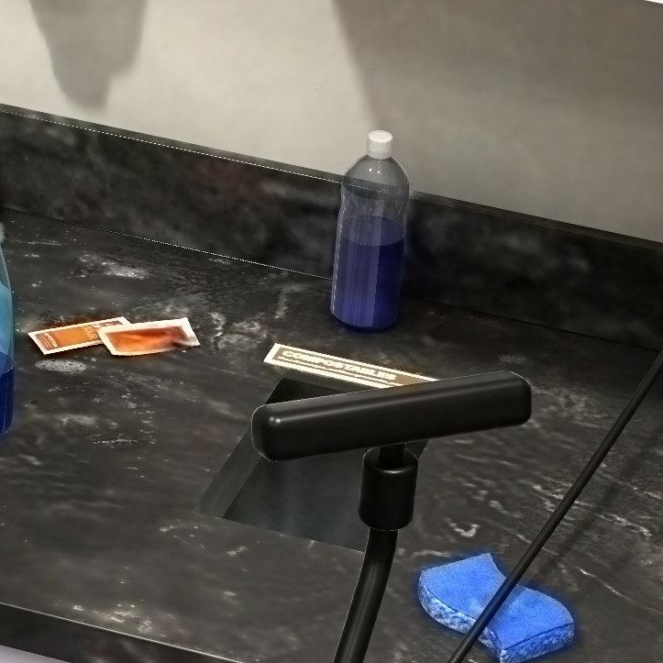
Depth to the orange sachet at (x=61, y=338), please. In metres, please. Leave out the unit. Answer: 2.67
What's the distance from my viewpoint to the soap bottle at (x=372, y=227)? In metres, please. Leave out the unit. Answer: 2.68
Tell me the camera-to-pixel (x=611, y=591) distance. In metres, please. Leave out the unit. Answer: 2.41
